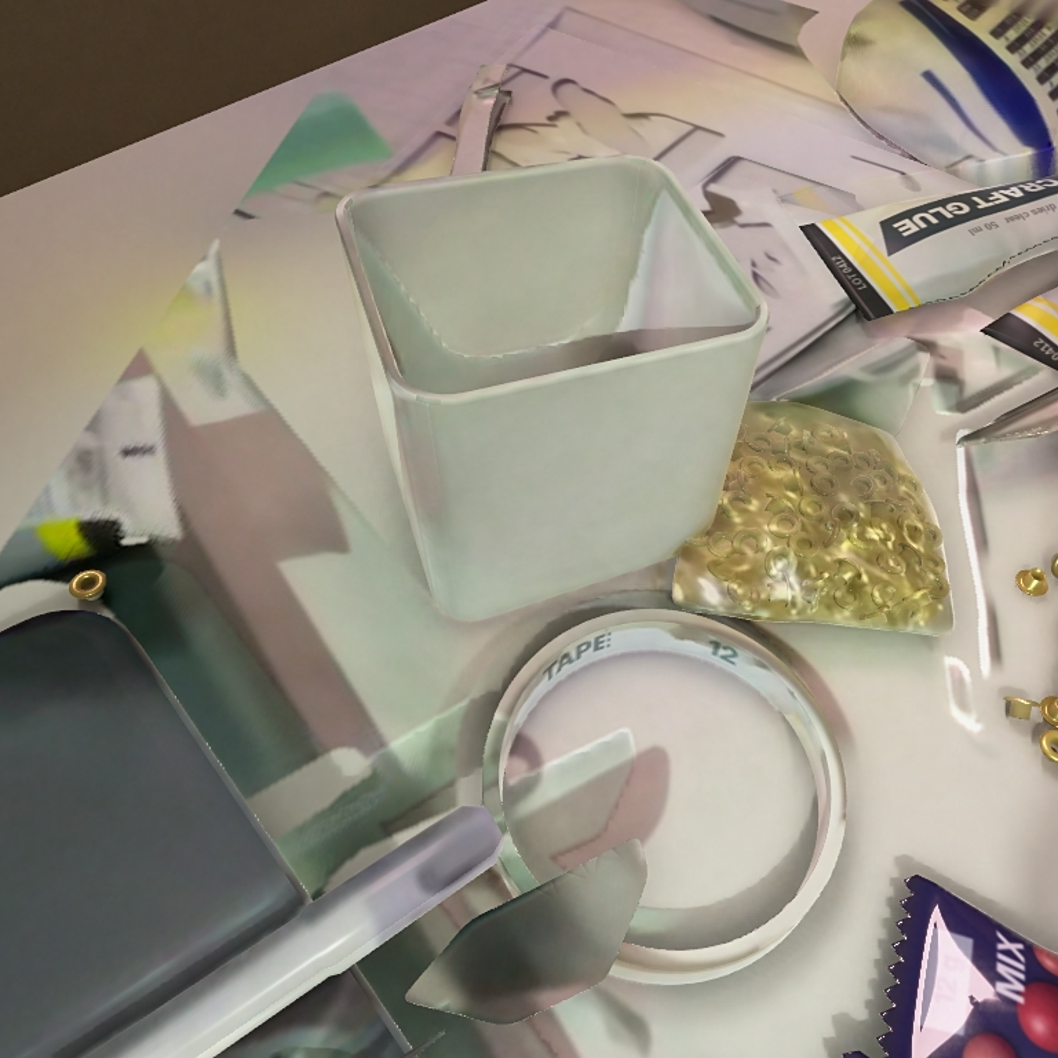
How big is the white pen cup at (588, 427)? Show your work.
Real size ≈ 10.8 cm
Opposite edges: (529, 165), (622, 574)
Apparent size = √((622 - 529)² + (574 - 165)²) = 419 px
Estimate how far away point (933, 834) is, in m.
0.200
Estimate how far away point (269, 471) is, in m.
0.255
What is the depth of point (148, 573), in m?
0.231
